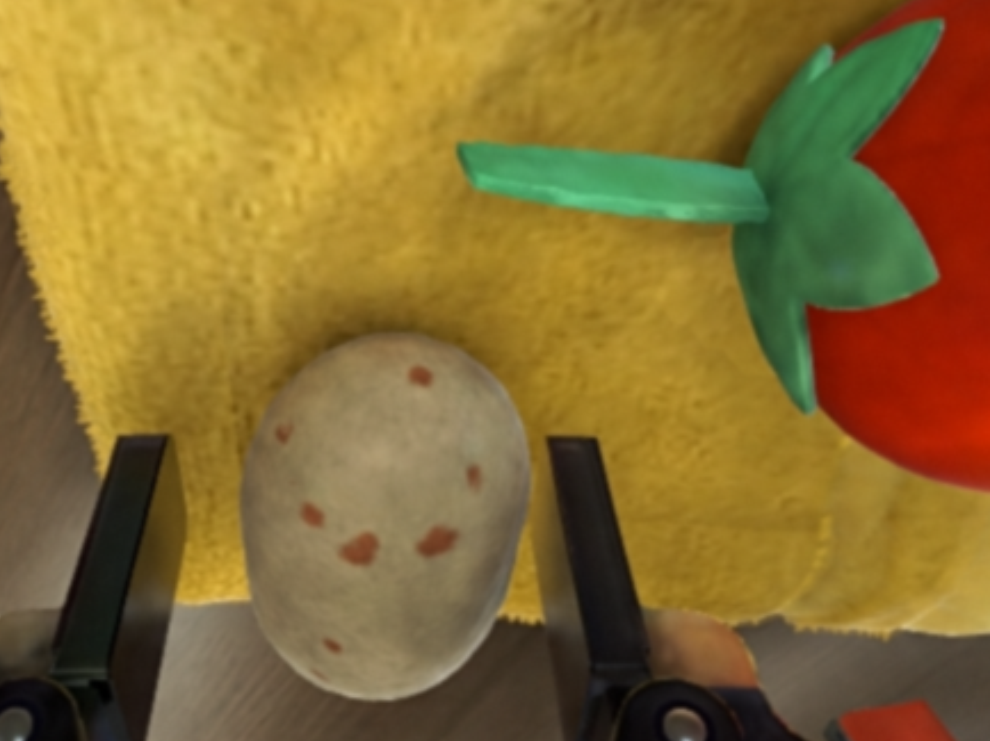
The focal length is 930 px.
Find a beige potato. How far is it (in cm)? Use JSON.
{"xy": [395, 507], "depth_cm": 10.5}
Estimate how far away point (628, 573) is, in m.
0.111
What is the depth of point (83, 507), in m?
0.193
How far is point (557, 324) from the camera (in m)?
0.139
